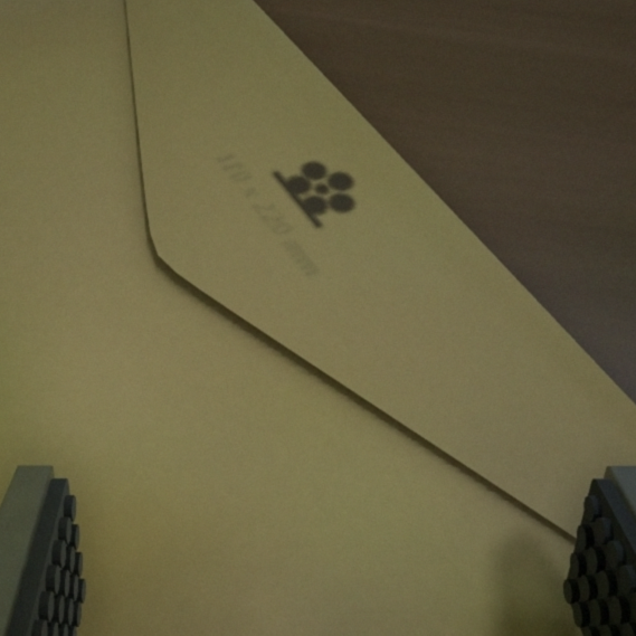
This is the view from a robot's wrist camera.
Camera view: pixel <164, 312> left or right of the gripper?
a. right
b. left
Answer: b. left
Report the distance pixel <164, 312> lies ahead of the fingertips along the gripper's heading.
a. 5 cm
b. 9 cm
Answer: a. 5 cm
